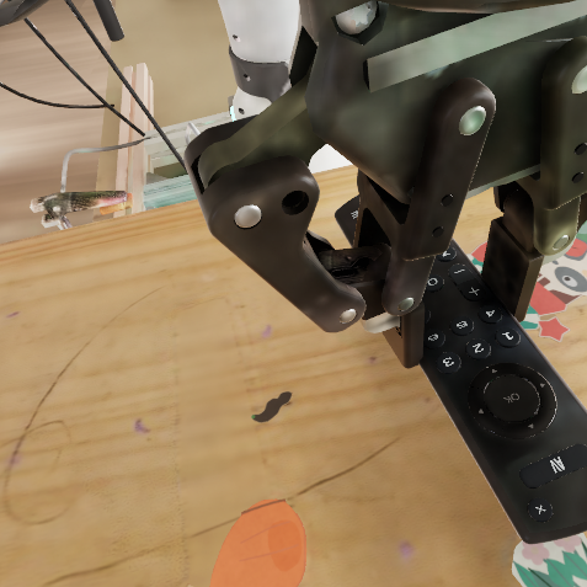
the spot at (80, 508) camera range	21.0 cm
nearer to lens (the black remote control at (532, 435) / the spot at (515, 138))	the spot at (515, 138)
the spot at (310, 303) depth (from camera)	12.8 cm
depth at the spot at (527, 145)	11.9 cm
the spot at (20, 492) distance from viewpoint	22.0 cm
distance from camera to the spot at (507, 425)	15.0 cm
distance from camera to the spot at (427, 121)	10.4 cm
